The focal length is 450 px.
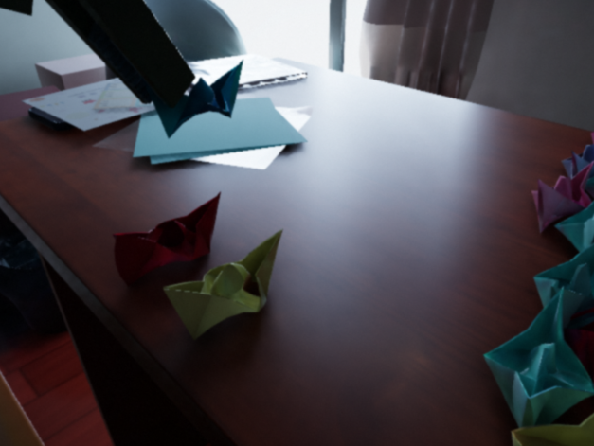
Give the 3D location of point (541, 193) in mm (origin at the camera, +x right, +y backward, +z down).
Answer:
(170, -315, -20)

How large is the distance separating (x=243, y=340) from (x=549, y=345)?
142 mm

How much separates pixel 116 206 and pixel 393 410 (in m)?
0.256

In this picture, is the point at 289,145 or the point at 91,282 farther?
the point at 289,145

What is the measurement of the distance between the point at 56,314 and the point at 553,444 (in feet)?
4.159

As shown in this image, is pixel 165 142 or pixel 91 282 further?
pixel 165 142

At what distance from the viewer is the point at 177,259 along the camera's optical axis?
27.1 centimetres

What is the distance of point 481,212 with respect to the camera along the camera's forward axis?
13.49 inches

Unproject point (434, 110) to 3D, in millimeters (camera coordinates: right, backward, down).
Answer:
(163, -538, -134)

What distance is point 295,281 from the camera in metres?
0.275

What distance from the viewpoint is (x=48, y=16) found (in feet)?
6.052

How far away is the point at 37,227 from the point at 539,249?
351 mm

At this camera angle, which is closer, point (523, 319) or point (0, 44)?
point (523, 319)

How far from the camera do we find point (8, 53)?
5.859 feet

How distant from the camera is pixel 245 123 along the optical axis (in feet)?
1.574

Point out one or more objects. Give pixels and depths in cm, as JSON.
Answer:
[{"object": "white printed card", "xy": [63, 107], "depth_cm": 51.0}, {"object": "blue paper boat", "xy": [210, 96], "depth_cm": 28.0}, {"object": "clear plastic film", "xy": [239, 159], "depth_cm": 41.7}, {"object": "pink paper boat", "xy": [563, 194], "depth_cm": 33.0}, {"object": "red paper boat", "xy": [185, 236], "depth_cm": 28.7}]

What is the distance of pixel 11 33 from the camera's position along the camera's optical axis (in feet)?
5.811

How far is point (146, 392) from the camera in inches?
30.38
